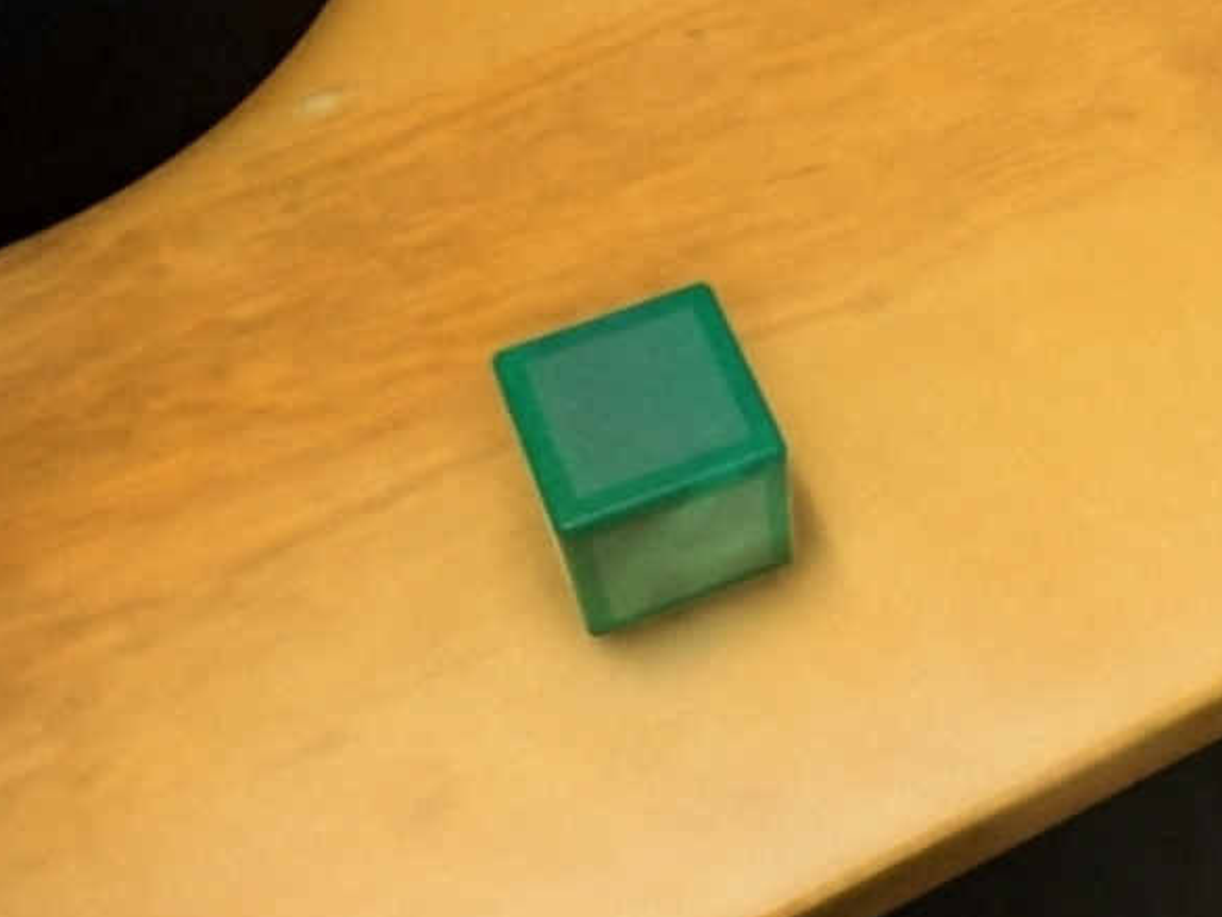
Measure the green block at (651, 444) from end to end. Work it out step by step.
Physical span ~ 3.8 cm
Edge pixels: (603, 315), (708, 596)
Apparent span = sqrt((708 - 603)**2 + (596 - 315)**2) = 300 px
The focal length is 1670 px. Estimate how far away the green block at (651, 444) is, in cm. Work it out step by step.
Distance = focal length * physical span / apparent span = 1670 * 3.8 / 300 = 21.2 cm
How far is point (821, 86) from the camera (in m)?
0.26
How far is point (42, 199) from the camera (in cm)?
24.7
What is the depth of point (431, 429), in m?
0.23
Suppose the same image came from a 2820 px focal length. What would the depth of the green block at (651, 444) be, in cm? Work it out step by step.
Distance = focal length * physical span / apparent span = 2820 * 3.8 / 300 = 35.7 cm
